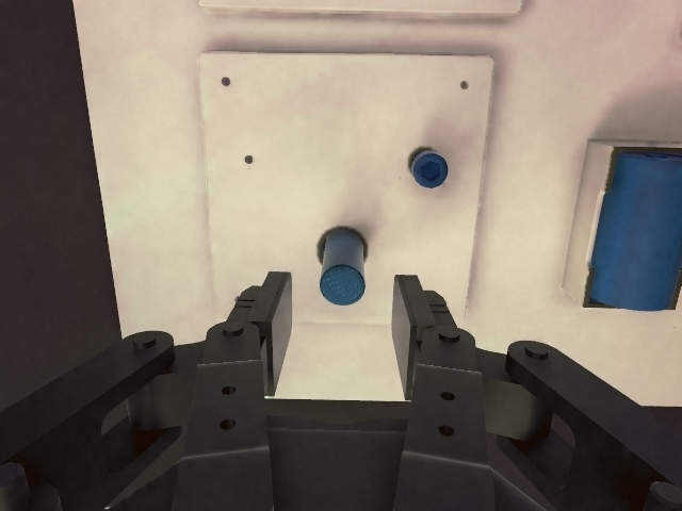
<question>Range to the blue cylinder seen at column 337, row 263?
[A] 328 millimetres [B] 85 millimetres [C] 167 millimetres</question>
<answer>[C] 167 millimetres</answer>
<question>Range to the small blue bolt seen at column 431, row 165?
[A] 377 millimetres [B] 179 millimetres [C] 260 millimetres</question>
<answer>[B] 179 millimetres</answer>
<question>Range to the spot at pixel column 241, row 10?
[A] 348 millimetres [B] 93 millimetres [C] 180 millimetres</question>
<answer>[C] 180 millimetres</answer>
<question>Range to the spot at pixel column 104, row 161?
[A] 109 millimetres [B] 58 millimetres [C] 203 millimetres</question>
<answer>[C] 203 millimetres</answer>
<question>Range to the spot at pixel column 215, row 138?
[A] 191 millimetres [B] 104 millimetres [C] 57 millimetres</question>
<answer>[A] 191 millimetres</answer>
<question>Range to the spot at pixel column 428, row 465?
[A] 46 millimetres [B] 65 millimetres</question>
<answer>[B] 65 millimetres</answer>
